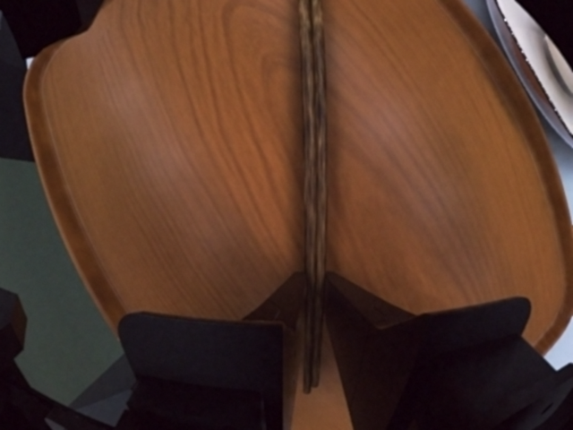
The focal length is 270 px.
Query: In the actual world, the surface at (x=518, y=229) is how far from the brown wooden chopstick at (x=305, y=81)?
A: 2.9 inches
B: 1.6 inches
C: 10.6 inches
D: 5.6 inches
Result: D: 5.6 inches
Query: In this photo, does the brown wooden chopstick at (x=305, y=81) lie less than 5 inches from the point the shot was taken from?
A: Yes
B: No
Result: A: Yes
Query: What's the depth to the surface at (x=420, y=293)?
A: 1.6 inches
B: 2.7 inches
C: 4.5 inches
D: 7.6 inches
Result: C: 4.5 inches
Query: How far off is the surface at (x=361, y=82) from whoever took this picture?
A: 4.4 inches
B: 9.5 inches
Result: A: 4.4 inches
Query: what is distance of the surface at (x=456, y=277) to the camera
A: 8.2 inches
B: 4.5 inches
C: 14.9 inches
Result: B: 4.5 inches
Query: From this vantage point, how far off is the surface at (x=569, y=245)?
A: 4.2 inches
B: 8.3 inches
C: 5.9 inches
Result: A: 4.2 inches
Query: Using depth, how far is the surface at (x=504, y=213) from the surface at (x=361, y=82)?
A: 41.3 inches
B: 4.1 inches
C: 19.2 inches
D: 8.9 inches
Result: B: 4.1 inches
